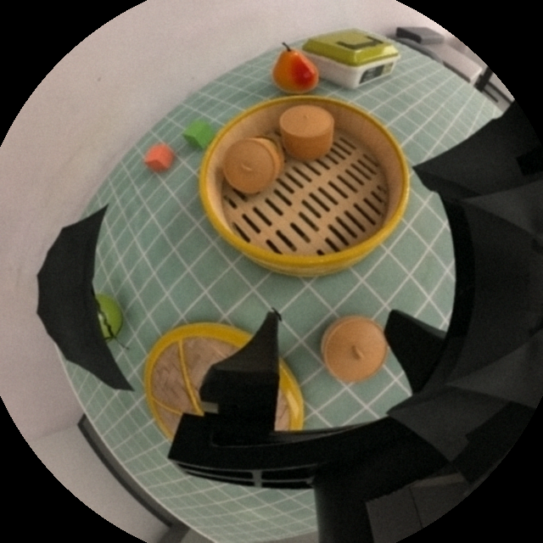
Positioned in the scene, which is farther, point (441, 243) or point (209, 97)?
point (209, 97)

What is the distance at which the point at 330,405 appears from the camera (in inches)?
7.73

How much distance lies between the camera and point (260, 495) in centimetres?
18.3

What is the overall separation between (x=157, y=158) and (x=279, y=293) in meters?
0.279

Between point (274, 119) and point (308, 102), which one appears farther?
point (274, 119)

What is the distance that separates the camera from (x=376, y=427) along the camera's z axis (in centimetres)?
3.6

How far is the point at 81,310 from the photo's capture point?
0.037 ft

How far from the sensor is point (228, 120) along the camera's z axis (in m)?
0.283

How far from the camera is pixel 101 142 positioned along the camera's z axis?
10.43 inches

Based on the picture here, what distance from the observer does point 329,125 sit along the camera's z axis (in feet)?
0.585

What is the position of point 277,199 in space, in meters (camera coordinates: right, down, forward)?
(0.006, -0.081, 0.223)

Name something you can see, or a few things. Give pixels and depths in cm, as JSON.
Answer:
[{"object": "orange-red block", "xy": [160, 157], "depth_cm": 26.1}, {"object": "green lidded storage box", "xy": [345, 53], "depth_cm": 18.2}, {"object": "yellow rimmed steamer basket", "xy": [354, 139], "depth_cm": 21.7}, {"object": "green block", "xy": [197, 136], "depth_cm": 25.1}, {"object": "orange red pear", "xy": [301, 74], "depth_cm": 21.6}]

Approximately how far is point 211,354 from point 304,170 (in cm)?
23.5

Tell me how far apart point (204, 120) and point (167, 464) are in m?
0.631

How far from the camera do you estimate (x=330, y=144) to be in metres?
0.205

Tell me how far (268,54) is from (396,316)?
618 mm

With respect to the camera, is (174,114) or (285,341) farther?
(174,114)

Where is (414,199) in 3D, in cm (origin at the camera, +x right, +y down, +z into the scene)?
(18.6, -9.3, 21.1)
